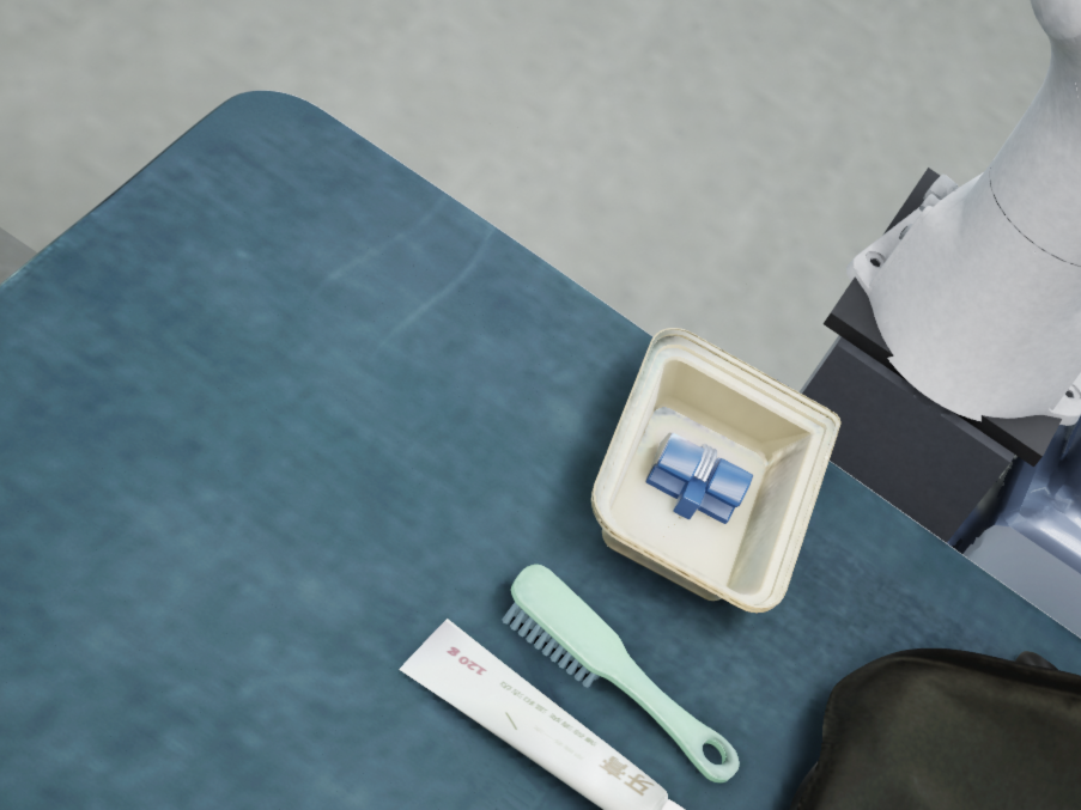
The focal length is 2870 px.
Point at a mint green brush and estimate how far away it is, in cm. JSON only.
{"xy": [595, 638], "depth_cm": 163.1}
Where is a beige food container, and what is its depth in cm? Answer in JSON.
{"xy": [718, 396], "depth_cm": 179.0}
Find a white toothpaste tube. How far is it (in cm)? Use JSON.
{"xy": [530, 725], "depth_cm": 157.3}
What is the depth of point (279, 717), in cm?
152.9
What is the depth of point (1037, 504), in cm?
196.6
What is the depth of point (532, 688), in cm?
159.8
